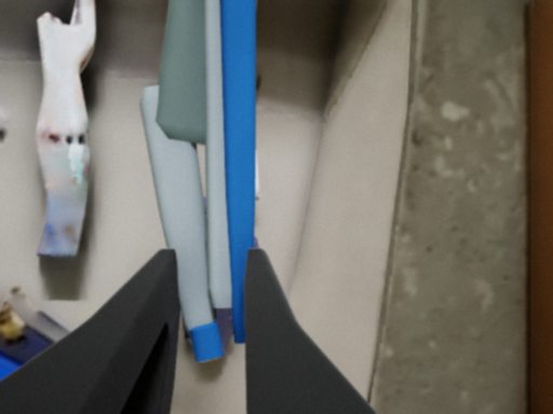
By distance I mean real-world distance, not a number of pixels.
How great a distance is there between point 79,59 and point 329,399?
139mm

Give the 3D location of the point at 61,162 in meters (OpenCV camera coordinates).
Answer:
(-0.060, -0.012, 0.181)

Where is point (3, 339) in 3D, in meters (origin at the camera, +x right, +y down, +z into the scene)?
(-0.077, 0.037, 0.185)

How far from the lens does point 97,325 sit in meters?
0.093

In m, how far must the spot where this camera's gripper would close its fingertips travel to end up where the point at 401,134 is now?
0.076

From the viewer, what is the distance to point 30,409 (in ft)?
0.239

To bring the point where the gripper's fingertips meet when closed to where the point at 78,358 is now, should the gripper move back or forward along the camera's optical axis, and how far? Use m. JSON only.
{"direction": "back", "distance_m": 0.047}

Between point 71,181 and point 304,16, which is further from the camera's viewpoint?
point 304,16

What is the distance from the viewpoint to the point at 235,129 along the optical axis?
0.124 m

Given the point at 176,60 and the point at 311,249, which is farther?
the point at 311,249

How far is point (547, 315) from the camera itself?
213 millimetres

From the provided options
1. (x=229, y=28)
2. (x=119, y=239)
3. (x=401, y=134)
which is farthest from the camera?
(x=119, y=239)

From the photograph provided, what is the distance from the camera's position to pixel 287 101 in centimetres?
21.9

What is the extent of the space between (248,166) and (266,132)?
0.306ft

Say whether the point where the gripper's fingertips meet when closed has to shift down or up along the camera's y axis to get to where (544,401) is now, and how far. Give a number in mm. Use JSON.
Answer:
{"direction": "down", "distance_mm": 51}

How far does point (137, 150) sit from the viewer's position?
203 mm

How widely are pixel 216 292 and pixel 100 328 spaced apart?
0.038 metres

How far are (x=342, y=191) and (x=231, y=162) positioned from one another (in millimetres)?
85

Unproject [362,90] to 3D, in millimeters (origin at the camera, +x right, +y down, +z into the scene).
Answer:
(27, -36, 203)

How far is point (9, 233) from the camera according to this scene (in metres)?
0.191

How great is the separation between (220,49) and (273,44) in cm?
9.6

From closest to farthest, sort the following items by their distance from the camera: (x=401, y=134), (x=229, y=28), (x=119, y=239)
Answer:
1. (x=229, y=28)
2. (x=401, y=134)
3. (x=119, y=239)

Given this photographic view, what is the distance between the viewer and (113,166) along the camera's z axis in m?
0.200

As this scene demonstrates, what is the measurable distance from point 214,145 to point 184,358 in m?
0.106

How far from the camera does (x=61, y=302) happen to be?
0.197 meters

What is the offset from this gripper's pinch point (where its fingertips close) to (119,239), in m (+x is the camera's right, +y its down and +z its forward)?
(-0.036, -0.003, 0.071)

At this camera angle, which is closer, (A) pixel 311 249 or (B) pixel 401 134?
(B) pixel 401 134
